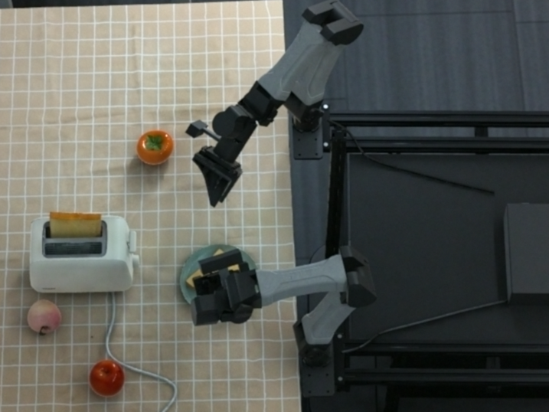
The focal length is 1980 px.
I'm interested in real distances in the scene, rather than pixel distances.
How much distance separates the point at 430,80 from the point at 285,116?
3.357ft

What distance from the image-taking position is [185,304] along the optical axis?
177.20 inches

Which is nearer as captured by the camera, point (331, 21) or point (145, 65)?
point (331, 21)

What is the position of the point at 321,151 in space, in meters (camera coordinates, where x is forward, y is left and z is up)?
(4.672, -0.110, 0.129)

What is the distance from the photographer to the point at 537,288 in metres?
4.484

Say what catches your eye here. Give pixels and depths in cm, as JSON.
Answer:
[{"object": "red apple", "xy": [108, 371], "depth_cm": 435.6}, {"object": "white toaster", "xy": [99, 271], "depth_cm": 439.3}, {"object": "pink peach", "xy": [43, 312], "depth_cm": 441.3}, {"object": "orange persimmon", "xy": [161, 149], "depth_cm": 462.3}]

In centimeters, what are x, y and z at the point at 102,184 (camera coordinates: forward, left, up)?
(464.3, 40.3, 4.9)

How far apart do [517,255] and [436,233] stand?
0.211 m

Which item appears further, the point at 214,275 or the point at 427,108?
the point at 427,108

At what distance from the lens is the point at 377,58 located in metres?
5.686

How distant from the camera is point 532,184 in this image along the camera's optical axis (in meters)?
4.687

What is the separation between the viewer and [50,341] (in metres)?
4.458

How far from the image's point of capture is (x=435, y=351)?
4462 mm

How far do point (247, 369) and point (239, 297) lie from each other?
445 millimetres

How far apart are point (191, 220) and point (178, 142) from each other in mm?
213

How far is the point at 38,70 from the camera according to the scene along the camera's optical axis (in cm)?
478.8

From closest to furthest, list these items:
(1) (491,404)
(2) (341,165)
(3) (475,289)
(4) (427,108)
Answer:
1. (2) (341,165)
2. (3) (475,289)
3. (1) (491,404)
4. (4) (427,108)

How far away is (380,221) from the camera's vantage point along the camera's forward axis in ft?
15.222
